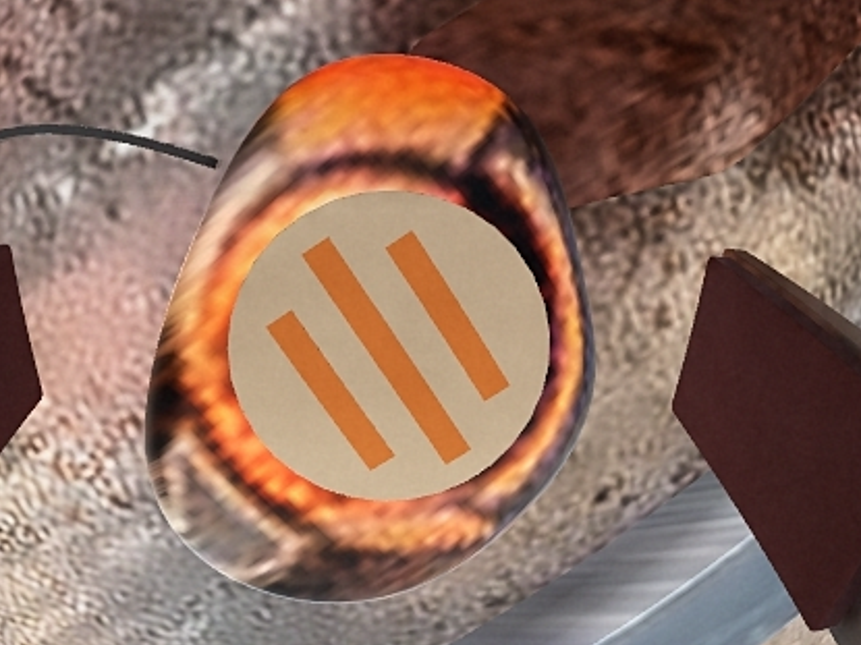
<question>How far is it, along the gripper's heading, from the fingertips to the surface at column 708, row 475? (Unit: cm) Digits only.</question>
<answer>3.0</answer>
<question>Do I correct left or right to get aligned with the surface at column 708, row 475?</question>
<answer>right</answer>
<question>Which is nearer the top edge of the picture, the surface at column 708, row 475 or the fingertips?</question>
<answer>the fingertips</answer>
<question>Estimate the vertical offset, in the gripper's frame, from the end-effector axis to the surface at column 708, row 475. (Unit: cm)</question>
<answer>down by 5.1</answer>
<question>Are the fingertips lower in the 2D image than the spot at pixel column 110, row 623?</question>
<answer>no</answer>
